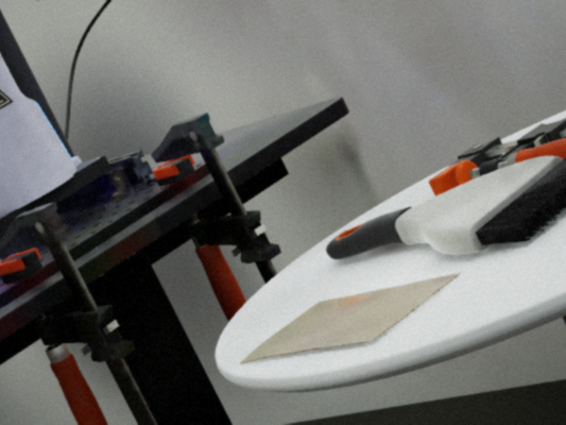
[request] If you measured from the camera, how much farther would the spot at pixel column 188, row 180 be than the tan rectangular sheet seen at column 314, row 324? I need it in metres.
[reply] 0.42 metres.
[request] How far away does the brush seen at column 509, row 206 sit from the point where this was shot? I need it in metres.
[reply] Close to 1.69 metres.
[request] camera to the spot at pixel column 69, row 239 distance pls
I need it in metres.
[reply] Close to 2.07 metres.
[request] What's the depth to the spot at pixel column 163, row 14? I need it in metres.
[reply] I'd say 3.66 metres.
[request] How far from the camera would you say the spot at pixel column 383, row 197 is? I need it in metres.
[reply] The camera is 3.52 metres from the spot at pixel column 383, row 197.
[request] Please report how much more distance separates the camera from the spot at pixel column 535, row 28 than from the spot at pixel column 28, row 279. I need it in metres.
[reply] The spot at pixel column 535, row 28 sits 1.20 metres further back.
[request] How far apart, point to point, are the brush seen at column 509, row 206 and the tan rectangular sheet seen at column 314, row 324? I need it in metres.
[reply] Looks like 0.18 metres.
